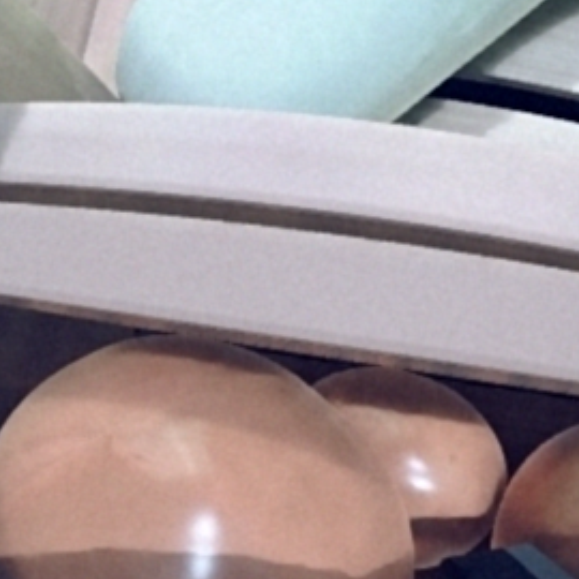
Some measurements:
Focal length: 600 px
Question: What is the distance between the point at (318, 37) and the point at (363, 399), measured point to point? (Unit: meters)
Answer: 0.071 meters

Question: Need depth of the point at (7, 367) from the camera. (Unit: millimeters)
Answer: 101 millimeters

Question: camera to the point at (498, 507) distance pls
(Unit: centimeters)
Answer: 11.6 centimeters

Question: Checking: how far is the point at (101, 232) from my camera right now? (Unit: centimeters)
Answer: 3.9 centimeters

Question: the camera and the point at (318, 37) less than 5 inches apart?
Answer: yes

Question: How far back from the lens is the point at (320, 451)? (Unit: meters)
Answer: 0.062 meters

